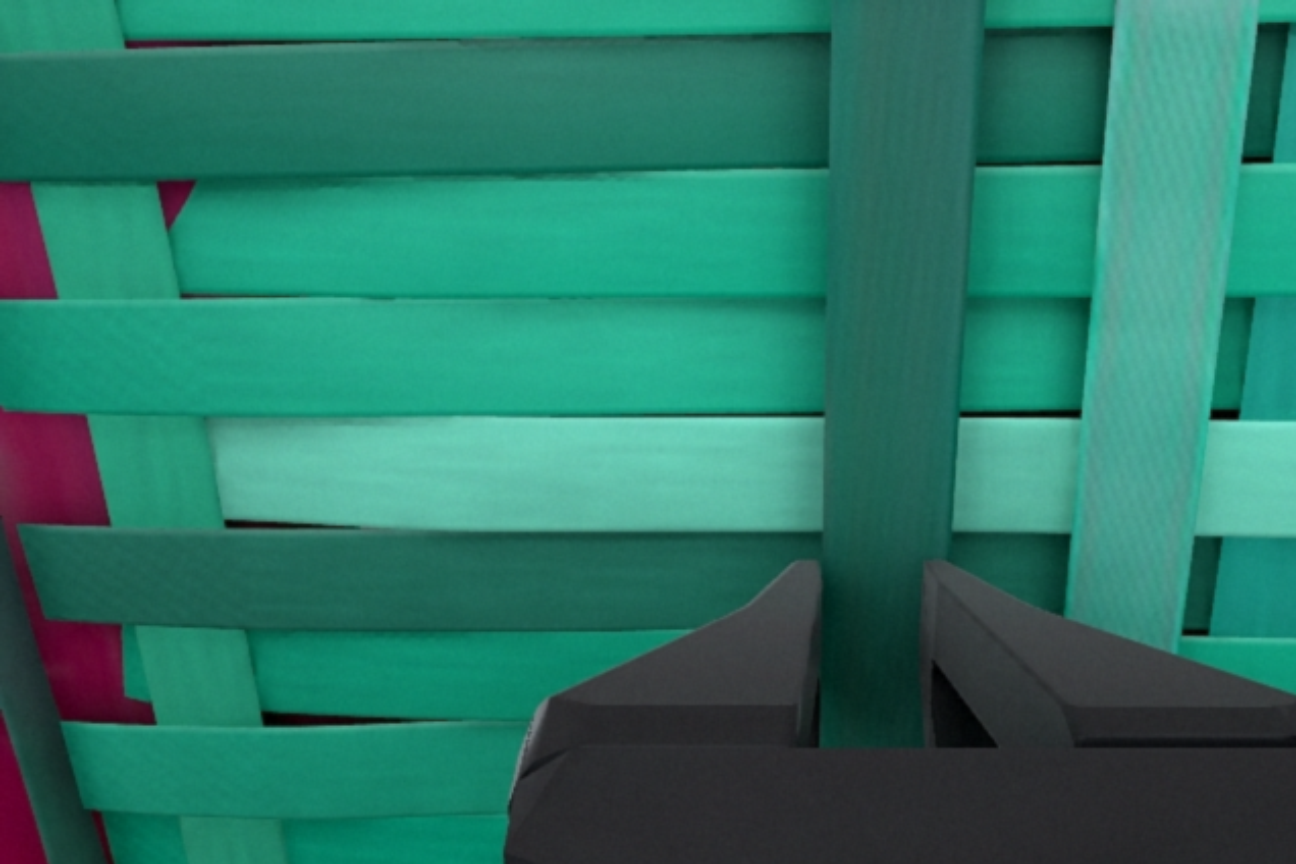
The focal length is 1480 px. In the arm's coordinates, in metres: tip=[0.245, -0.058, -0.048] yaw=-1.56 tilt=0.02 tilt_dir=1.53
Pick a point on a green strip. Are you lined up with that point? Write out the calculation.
Green strip: pixel (1193, 80)
Going straight down, the gripper lands at: (865, 540)
Error right in the picture ≈ 0.034 m
Error up in the picture ≈ 0.063 m
Picture right, in the arm's axes = (cos(yaw), sin(yaw)) = (cos(-1.56), sin(-1.56)) = (0.011, -1.000)
Picture up, in the arm's axes = (-sin(yaw), cos(yaw)) = (1.000, 0.011)
Move = error right · picture right + error up · picture up = 0.034 · (0.011, -1.000) + 0.063 · (1.000, 0.011) = (0.063, -0.033) m
Target = tip + move = (0.245, -0.058) + (0.063, -0.033) = (0.308, -0.091) m
Length of the move = √(0.063² + (-0.033)²) = 0.071 m
Lined up (within 0.02 m)? 0.071 ≥ 0.02, so no
